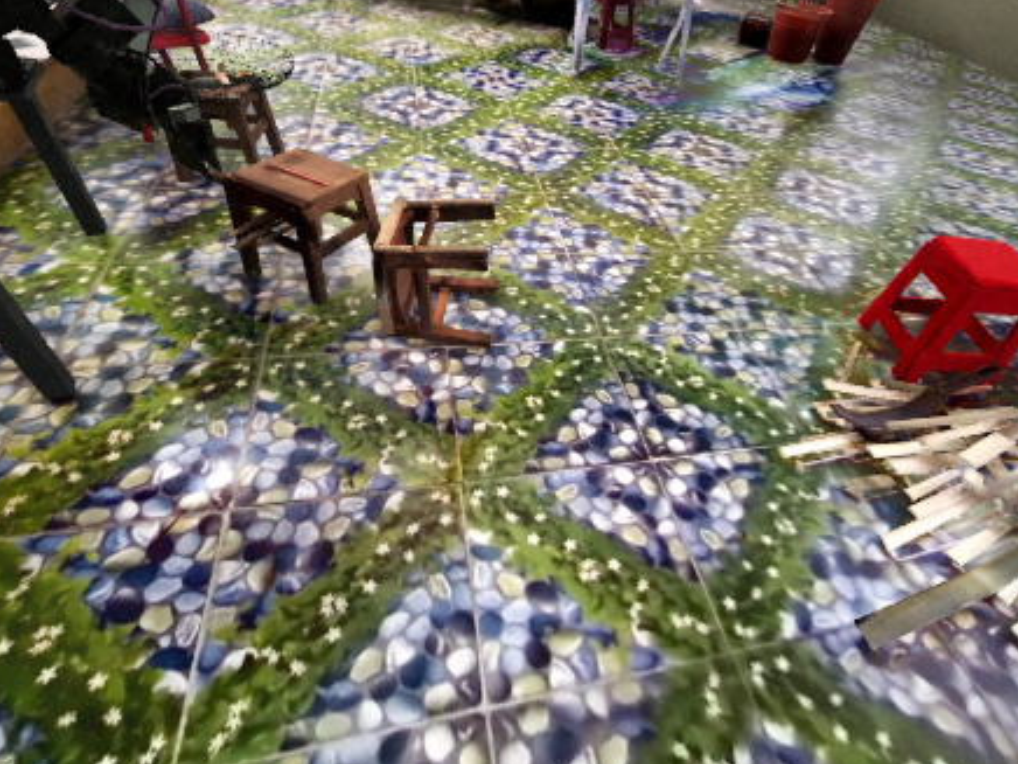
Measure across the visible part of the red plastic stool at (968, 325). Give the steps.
True span ≈ 35.3 cm
Edge pixels: (903, 268), (1010, 361)
Span in pixels = √((1010 - 903)² + (361 - 268)²) = 142 px
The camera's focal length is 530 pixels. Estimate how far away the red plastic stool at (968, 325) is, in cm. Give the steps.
Distance = focal length · true span / span in pixels = 530 · 35.3 / 142 = 131.8 cm
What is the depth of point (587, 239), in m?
1.714
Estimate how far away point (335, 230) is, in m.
1.571
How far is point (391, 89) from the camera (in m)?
2.391
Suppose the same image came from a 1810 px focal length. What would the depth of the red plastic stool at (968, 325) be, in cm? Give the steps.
Distance = focal length · true span / span in pixels = 1810 · 35.3 / 142 = 450.0 cm
